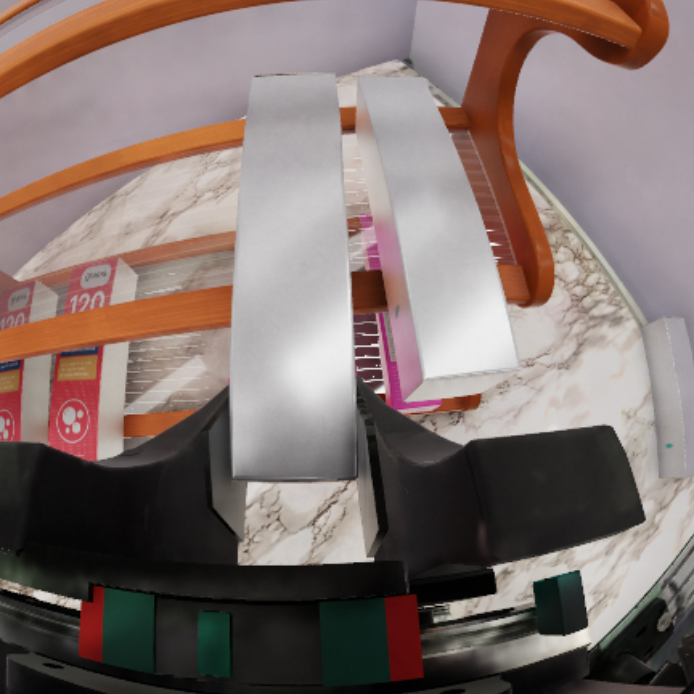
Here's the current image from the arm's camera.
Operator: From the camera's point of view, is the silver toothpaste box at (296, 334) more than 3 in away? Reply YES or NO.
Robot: YES
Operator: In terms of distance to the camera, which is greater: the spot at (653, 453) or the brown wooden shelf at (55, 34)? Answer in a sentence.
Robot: When the spot at (653, 453) and the brown wooden shelf at (55, 34) are compared by camera distance, the farther is the spot at (653, 453).
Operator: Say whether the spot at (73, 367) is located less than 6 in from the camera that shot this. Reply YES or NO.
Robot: NO
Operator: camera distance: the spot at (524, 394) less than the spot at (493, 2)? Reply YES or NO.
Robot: NO
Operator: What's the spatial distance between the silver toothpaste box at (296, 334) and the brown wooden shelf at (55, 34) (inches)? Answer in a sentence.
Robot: Measured in 3D, the distance from the silver toothpaste box at (296, 334) to the brown wooden shelf at (55, 34) is 5 in.
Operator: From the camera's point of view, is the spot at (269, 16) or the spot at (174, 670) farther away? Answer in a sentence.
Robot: Of the spot at (174, 670) and the spot at (269, 16), the more remote from the camera is the spot at (269, 16).
